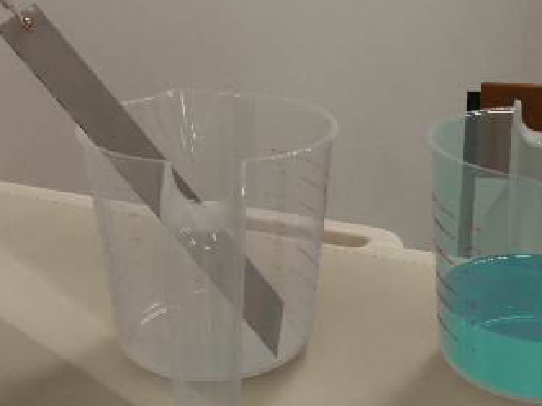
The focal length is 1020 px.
The distance from the camera to the point at (136, 36) is 1.189 m.
Looking at the metal plate near (38, 56) and the point at (28, 87), the camera sits closer to the metal plate near (38, 56).
The depth of the translucent blue cylinder near (526, 293) is 0.326 m.
The estimated depth of the point at (403, 136) from the camera is 2.272 m.
Between the point at (123, 94) and the point at (382, 207), the object deeper in the scene is the point at (382, 207).
The distance from the camera to the point at (388, 398) is 0.354 m.
